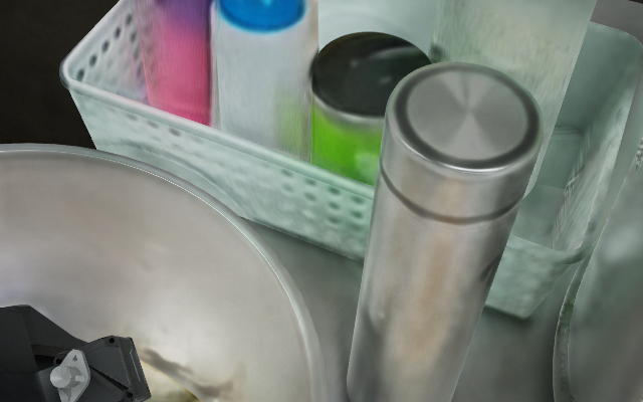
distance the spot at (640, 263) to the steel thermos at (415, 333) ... 0.109 m
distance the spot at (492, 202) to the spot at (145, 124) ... 0.282 m
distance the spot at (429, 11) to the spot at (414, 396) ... 0.315 m
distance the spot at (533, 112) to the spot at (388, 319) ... 0.129 m
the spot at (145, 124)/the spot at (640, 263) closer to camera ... the spot at (640, 263)
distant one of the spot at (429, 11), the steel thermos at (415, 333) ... the spot at (429, 11)
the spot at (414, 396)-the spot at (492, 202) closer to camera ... the spot at (492, 202)
